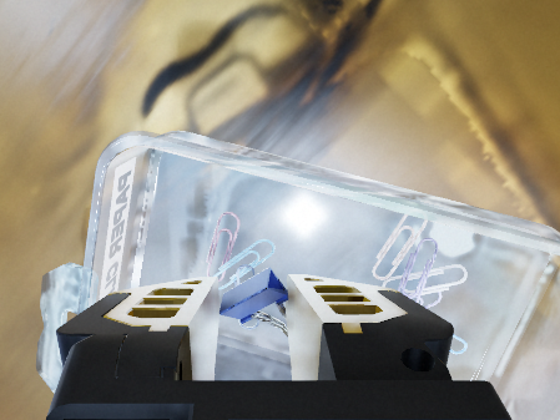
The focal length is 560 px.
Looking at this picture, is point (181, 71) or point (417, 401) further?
point (181, 71)

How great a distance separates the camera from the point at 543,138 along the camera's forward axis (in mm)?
178

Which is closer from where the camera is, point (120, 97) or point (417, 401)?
point (417, 401)

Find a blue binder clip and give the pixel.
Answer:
[257,299]

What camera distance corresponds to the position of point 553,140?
178 millimetres

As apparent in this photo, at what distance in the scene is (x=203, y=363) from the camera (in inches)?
5.22

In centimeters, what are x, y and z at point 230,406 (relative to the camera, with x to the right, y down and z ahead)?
(-0.7, 2.9, 8.1)

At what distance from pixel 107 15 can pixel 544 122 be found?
0.461 ft

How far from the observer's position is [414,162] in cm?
18.5

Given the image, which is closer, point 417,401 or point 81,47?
point 417,401

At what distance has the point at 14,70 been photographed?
7.44 inches

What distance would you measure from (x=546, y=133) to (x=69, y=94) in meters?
0.155

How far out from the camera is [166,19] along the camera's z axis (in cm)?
17.8

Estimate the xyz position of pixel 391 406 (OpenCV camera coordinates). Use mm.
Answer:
(17, 29, 83)

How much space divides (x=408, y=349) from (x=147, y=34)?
0.431ft

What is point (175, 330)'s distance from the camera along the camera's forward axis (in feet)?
0.337

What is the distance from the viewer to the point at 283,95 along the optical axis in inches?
7.17

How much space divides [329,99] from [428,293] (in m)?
0.074
